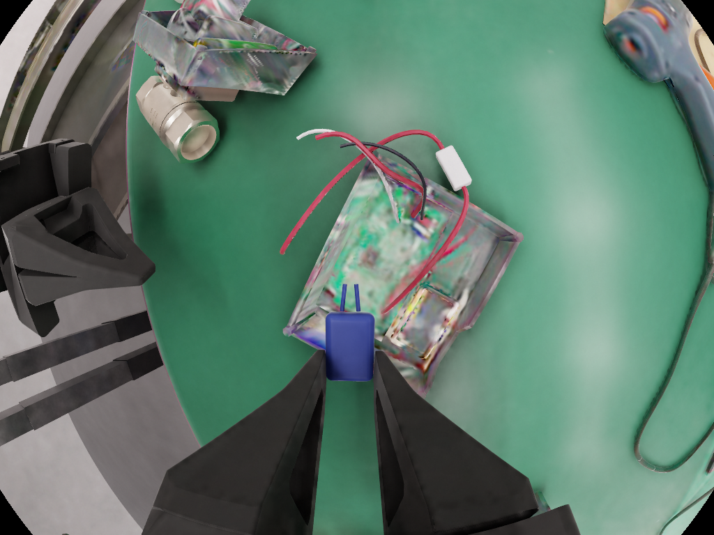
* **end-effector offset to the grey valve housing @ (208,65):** 6.1 cm left; 11.9 cm up; 3.9 cm forward.
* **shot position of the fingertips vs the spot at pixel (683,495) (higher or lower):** Higher.
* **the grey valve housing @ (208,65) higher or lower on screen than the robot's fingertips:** Higher.
